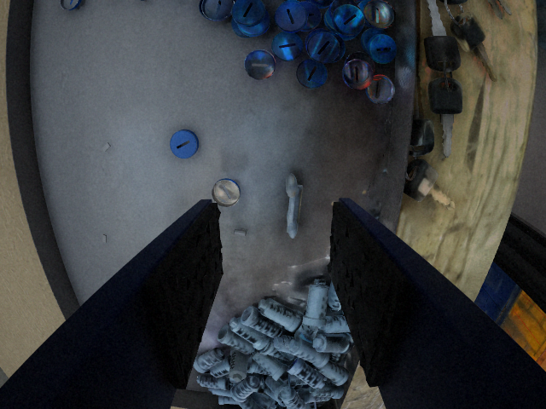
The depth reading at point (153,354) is 3.8 centimeters.
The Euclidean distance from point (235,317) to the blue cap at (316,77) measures 17.9 centimeters.
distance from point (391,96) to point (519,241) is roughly 72.0 centimeters
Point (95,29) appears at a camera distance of 13.5 centimeters.
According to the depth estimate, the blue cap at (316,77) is 14.6 centimeters from the camera.
